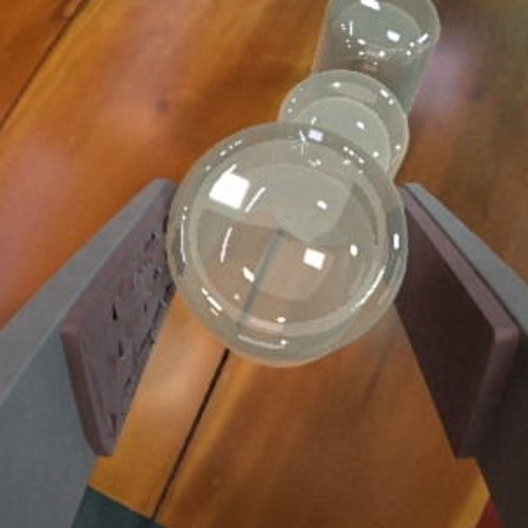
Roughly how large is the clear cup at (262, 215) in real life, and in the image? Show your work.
True size ≈ 4.0 cm
Edges: (202, 155), (372, 325)
Size in the image = √((372 - 202)² + (325 - 155)²) = 240 px
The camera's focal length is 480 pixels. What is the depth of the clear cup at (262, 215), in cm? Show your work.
Depth = focal length · true size / size in the image = 480 · 4.0 / 240 = 8.0 cm
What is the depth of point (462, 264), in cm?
6.0
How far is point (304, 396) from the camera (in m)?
0.189
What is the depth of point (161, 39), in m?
0.225
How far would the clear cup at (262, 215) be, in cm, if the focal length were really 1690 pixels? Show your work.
Depth = focal length · true size / size in the image = 1690 · 4.0 / 240 = 28.2 cm
